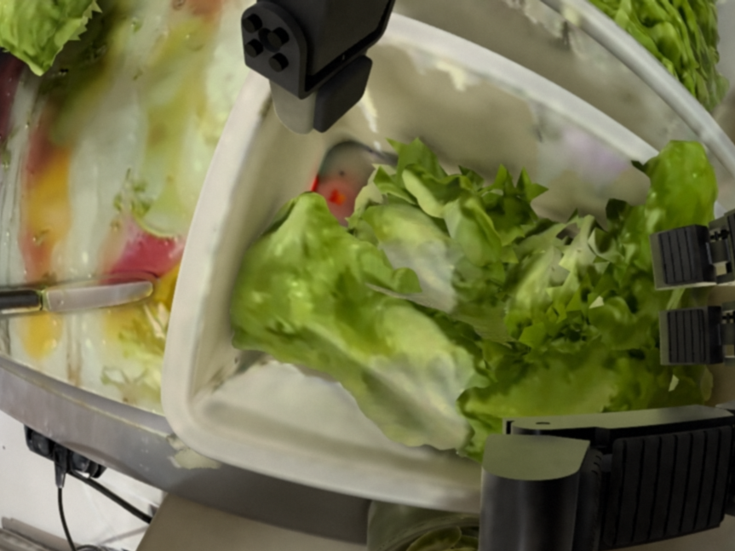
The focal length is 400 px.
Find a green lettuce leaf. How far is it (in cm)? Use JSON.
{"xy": [475, 232], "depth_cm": 15.7}
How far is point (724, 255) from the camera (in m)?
0.115
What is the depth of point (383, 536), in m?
0.218
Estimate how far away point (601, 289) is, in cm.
20.4
